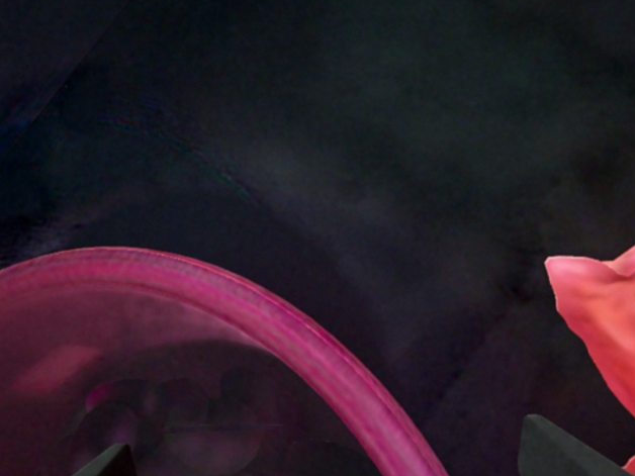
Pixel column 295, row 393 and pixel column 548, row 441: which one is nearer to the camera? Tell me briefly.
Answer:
Pixel column 548, row 441 is nearer the lens.
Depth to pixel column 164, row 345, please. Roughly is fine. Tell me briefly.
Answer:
It's about 12 inches away.
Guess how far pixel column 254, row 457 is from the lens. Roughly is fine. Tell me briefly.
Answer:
Roughly 11 inches.
